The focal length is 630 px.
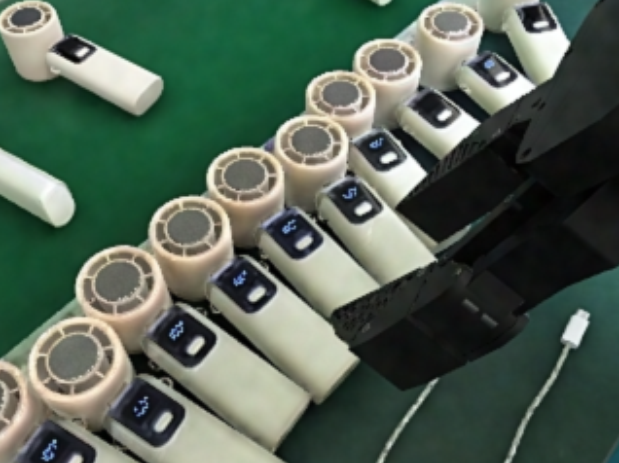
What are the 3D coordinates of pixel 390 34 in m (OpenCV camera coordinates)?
(0.080, -0.199, 0.650)

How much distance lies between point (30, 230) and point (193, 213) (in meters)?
0.167

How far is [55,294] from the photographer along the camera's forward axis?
1.532 ft

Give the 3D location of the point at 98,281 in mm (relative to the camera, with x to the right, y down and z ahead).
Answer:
(-135, 32, 395)

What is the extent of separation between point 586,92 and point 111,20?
2.039 ft

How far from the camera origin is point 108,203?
20.47 inches

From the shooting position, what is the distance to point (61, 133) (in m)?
0.570

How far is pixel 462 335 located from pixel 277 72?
46.9 cm

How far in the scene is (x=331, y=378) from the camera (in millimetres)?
389

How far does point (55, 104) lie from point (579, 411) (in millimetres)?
509

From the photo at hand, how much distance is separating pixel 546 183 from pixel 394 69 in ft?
1.244

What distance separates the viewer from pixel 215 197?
1.444 ft

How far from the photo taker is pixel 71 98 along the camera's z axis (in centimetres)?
59.8

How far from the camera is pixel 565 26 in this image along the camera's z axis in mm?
637

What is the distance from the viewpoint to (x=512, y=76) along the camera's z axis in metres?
0.537

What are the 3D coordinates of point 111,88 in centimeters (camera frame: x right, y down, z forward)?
(-17.9, -12.9, 56.4)

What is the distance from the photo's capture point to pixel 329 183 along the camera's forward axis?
471 millimetres
